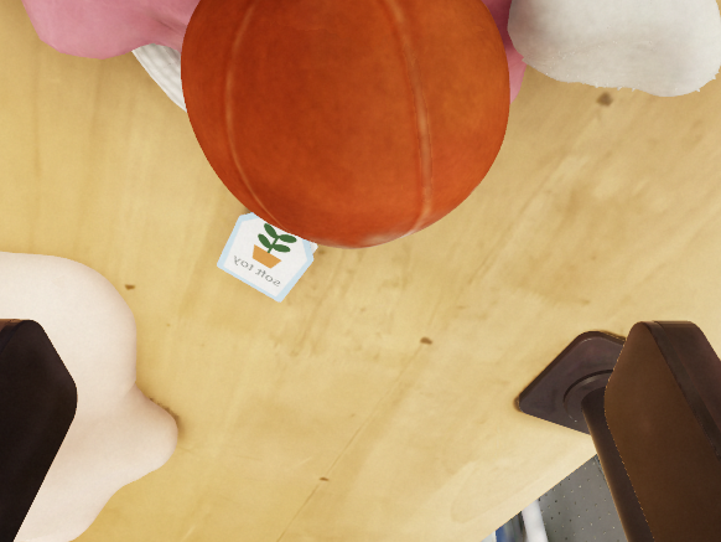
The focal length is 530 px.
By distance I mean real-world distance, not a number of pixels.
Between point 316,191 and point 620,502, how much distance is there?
0.711 feet

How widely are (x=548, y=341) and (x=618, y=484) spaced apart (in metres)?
0.071

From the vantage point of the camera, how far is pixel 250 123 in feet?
0.352

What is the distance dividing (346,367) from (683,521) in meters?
0.224

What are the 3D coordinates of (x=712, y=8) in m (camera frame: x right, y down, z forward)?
(0.082, -0.061, 0.119)

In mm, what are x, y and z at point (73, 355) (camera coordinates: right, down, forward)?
(-128, 38, 240)

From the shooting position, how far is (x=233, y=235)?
21.6 cm

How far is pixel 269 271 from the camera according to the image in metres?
0.224

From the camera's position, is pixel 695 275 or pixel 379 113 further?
pixel 695 275

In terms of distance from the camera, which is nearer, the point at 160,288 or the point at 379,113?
the point at 379,113

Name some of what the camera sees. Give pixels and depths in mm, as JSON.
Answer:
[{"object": "plush radish", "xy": [406, 119], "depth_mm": 102}]

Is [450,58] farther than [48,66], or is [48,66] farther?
[48,66]

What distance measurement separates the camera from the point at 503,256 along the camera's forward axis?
22.8 cm

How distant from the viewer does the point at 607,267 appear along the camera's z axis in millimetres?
231

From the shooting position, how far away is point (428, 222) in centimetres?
12.7

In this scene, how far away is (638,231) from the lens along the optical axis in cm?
21.8

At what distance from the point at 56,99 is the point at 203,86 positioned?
4.09 inches

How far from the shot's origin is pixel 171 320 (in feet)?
0.850
